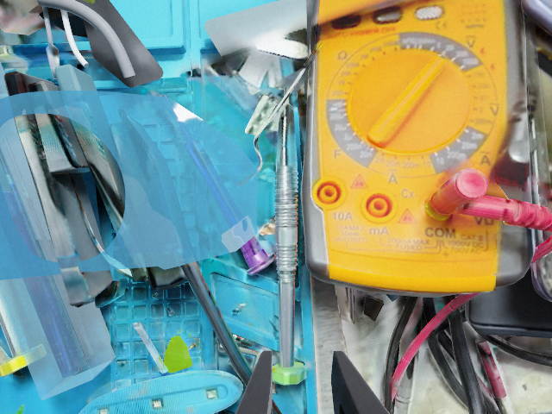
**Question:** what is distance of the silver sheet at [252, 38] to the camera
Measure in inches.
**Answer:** 6.4 inches

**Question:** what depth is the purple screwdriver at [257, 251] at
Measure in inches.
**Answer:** 6.3 inches

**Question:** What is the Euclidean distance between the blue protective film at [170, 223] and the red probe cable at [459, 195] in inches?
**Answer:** 3.9 inches

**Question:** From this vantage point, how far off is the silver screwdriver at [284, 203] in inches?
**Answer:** 6.3 inches

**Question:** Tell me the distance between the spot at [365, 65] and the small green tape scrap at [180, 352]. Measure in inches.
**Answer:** 5.9 inches

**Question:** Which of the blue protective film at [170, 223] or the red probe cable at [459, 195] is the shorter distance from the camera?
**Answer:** the red probe cable

